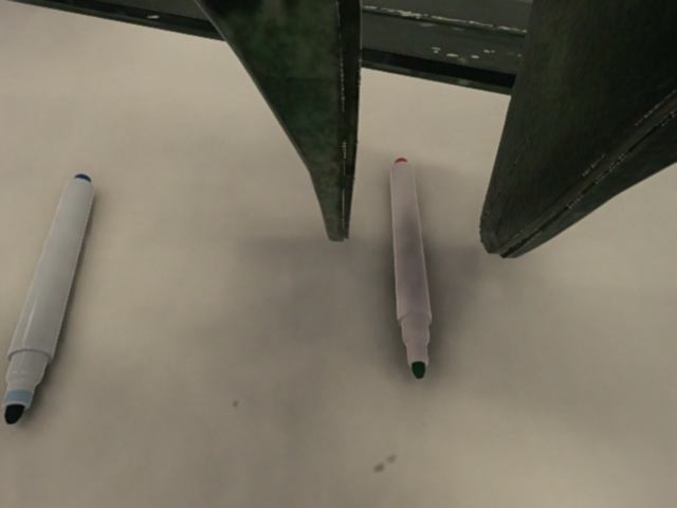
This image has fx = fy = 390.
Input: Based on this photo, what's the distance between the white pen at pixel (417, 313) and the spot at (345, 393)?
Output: 2.8 cm
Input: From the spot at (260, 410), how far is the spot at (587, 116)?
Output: 9.2 cm
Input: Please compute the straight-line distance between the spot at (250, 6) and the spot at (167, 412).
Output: 8.8 cm
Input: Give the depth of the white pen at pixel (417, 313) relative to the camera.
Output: 10.4 cm
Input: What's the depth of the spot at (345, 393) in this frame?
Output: 9.8 cm
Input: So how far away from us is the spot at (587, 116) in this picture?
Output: 7.0 cm
